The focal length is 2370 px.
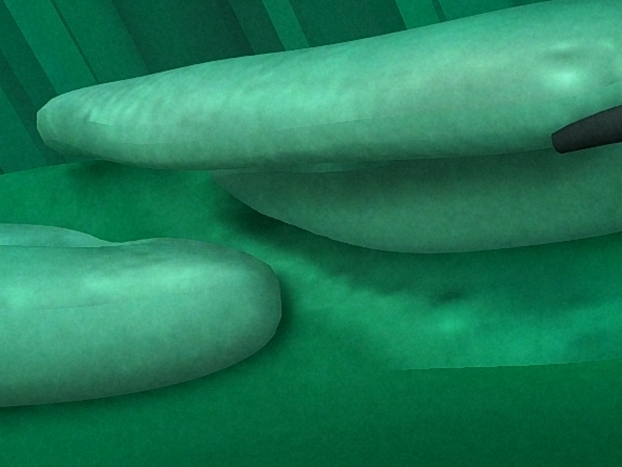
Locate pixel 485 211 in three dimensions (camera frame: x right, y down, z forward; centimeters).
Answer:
(3.1, -0.4, 42.1)

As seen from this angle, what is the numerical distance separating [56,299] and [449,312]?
70 millimetres

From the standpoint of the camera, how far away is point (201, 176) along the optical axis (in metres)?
0.467

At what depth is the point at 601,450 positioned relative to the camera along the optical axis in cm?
42.2

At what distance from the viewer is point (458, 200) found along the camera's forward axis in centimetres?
42.1

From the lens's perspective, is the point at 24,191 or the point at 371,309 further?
the point at 24,191

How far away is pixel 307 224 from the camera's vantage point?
44.5 centimetres

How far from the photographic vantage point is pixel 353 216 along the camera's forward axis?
43.3cm

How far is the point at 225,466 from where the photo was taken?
44.3 cm

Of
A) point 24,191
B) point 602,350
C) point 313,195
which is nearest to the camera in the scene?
point 602,350

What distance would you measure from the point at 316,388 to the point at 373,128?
0.062 m

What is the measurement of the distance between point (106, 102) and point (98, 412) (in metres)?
0.058

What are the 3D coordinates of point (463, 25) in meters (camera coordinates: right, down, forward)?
(0.025, -0.035, 0.394)

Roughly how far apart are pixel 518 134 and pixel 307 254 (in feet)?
0.247

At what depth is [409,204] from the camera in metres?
0.425

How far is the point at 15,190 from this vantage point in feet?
1.581

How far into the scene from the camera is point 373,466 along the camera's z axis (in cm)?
43.9

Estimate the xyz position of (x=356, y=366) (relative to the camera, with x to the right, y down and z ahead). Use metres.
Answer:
(0.008, 0.024, 0.428)

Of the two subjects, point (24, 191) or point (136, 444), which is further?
point (24, 191)

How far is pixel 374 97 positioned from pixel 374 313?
0.054 m

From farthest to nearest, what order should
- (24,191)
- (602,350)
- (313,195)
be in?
(24,191) → (313,195) → (602,350)

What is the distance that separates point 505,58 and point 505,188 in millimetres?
42
